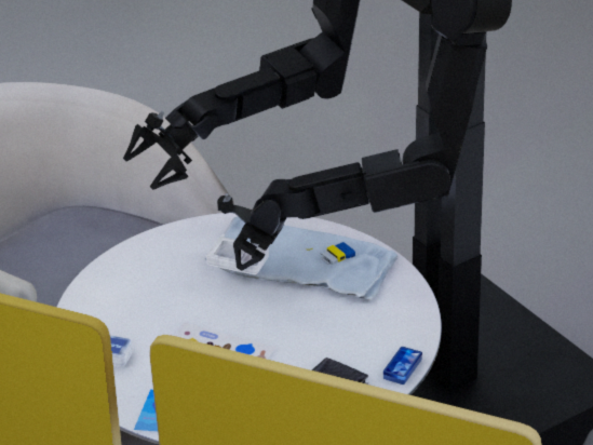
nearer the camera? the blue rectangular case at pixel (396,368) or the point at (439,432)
point at (439,432)

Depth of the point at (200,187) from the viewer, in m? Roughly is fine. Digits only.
5.1

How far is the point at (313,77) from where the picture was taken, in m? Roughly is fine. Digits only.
4.7

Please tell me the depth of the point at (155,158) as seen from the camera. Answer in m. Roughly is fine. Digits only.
5.2

